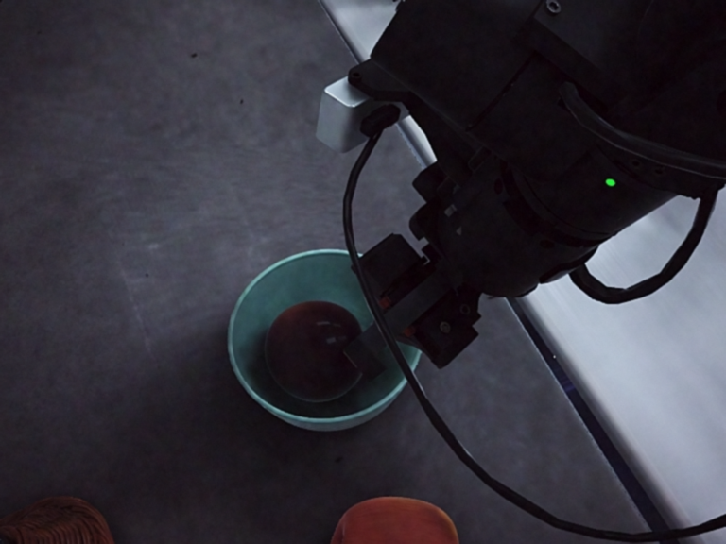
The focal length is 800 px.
The surface at (x=425, y=9) is it farther from camera than the dark red fruit near (x=317, y=335)? (Y/N)
N

Give the depth of the surface at (x=482, y=212) relative to the camera. [m] Leave out the unit.
0.313

Camera-to-surface at (x=322, y=1) range? [m] Leave out the unit.
0.747

Length of the straight line joining the dark red fruit near (x=317, y=335) and the surface at (x=322, y=1)? [m] Leave out the unit.
0.398

